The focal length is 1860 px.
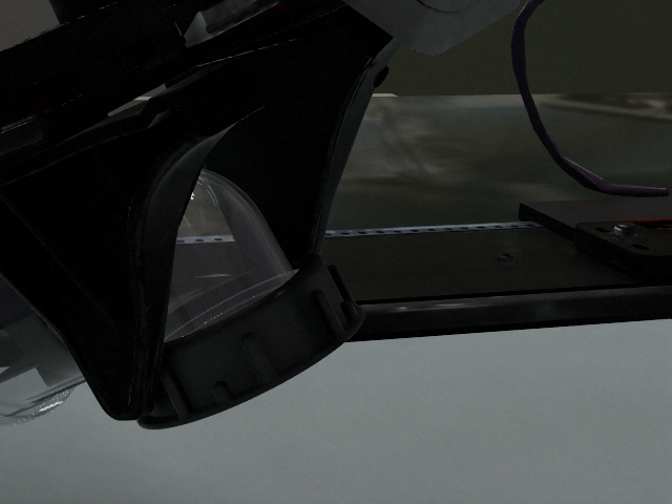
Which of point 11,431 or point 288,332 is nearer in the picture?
point 288,332

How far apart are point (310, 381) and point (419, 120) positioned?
1.935 feet

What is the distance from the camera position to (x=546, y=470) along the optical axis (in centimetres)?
65.3

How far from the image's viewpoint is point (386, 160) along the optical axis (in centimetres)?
116.0

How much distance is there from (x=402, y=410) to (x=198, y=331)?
23.6 cm

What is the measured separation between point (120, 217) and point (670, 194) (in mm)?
704

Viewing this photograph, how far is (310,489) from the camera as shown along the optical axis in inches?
24.51

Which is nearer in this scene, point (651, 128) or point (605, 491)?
point (605, 491)

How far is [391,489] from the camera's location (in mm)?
627

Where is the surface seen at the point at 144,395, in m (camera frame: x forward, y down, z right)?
(0.483, 0.037, -0.050)

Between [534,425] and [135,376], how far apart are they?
256mm

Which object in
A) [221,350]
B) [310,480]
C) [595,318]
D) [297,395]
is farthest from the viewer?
[595,318]

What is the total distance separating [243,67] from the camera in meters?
0.414

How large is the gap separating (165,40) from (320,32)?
0.147 ft

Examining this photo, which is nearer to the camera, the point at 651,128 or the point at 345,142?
the point at 345,142

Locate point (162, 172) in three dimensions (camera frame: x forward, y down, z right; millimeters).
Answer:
(418, -18, -39)

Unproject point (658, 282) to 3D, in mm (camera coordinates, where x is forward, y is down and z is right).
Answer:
(909, 15, 158)

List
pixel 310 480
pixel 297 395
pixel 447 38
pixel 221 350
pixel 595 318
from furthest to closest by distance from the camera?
pixel 595 318 → pixel 297 395 → pixel 310 480 → pixel 221 350 → pixel 447 38

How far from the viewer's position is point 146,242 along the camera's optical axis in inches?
17.46

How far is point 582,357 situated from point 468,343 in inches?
1.90

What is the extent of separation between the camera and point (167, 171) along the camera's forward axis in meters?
0.419

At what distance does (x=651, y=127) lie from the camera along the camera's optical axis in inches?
52.33

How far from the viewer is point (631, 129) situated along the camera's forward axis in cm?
131.6
